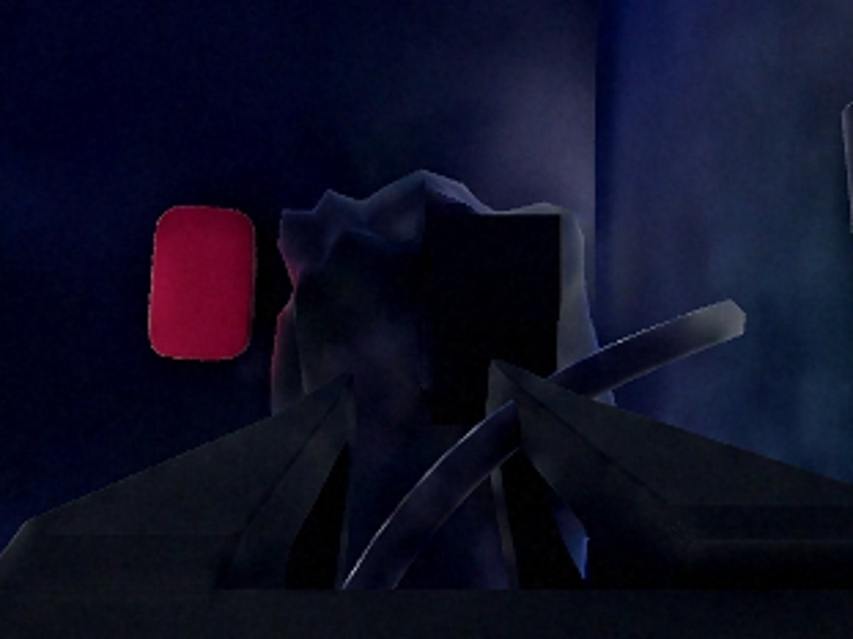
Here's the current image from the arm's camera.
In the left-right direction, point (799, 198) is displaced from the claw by 7 cm to the right.
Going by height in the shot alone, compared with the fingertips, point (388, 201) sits higher.
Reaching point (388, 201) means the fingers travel 1 cm to the left, 2 cm up and 6 cm forward.
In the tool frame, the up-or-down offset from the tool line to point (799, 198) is 4 cm up.
